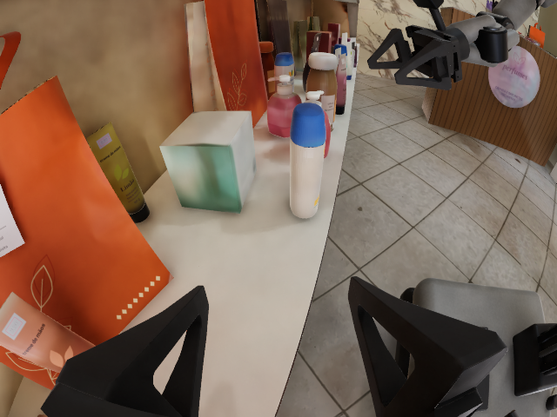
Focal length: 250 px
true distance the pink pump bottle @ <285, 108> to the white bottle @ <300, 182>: 8.0 in.
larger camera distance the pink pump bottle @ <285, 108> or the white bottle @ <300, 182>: The pink pump bottle.
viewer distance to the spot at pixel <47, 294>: 5.3 in.
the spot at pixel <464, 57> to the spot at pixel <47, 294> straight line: 21.7 in.
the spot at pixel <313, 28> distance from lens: 31.9 in.
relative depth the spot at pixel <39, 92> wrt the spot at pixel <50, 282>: -1.5 in.
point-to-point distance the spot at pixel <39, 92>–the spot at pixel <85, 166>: 2.8 in.
